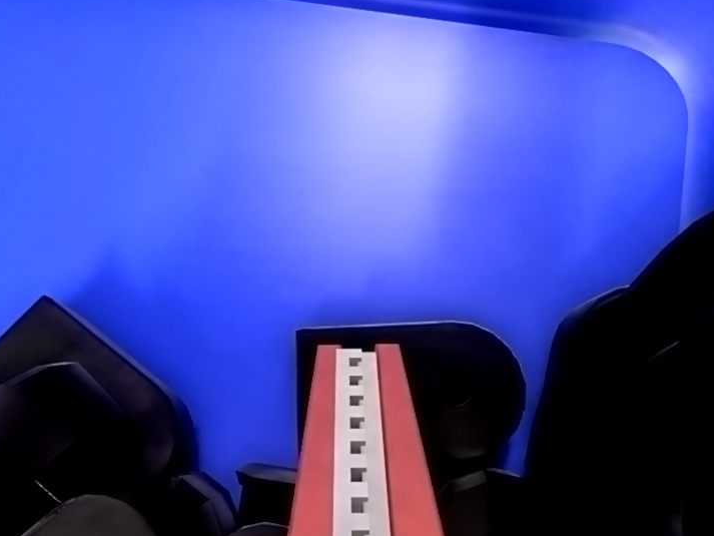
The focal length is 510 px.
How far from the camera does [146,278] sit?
0.125 meters

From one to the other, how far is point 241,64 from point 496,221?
0.258 feet

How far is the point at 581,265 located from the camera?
4.74 inches

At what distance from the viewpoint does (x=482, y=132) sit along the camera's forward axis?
0.424 feet

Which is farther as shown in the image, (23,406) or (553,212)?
(553,212)

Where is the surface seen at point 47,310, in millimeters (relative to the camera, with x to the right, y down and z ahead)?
(-64, 9, 104)

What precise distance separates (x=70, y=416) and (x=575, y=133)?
124mm

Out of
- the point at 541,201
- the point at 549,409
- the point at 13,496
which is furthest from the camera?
the point at 541,201

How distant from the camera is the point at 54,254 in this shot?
0.127m

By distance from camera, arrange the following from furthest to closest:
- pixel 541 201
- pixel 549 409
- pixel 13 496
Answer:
pixel 541 201 > pixel 549 409 > pixel 13 496

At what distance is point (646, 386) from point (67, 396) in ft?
0.315

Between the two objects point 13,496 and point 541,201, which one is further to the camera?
point 541,201

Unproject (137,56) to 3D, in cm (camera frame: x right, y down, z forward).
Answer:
(-6.0, -5.8, 13.9)

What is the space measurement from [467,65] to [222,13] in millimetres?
68

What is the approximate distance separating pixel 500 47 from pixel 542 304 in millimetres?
67

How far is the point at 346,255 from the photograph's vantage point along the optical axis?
0.124m

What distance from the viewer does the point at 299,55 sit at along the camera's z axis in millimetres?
137

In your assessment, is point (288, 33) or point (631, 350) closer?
point (631, 350)

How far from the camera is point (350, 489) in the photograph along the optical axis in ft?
0.196

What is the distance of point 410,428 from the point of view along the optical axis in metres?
0.068

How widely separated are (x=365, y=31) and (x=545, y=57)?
0.155ft

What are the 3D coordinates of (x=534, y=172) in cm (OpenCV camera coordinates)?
(4.3, -2.3, 12.6)

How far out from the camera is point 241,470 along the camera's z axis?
10.1 cm
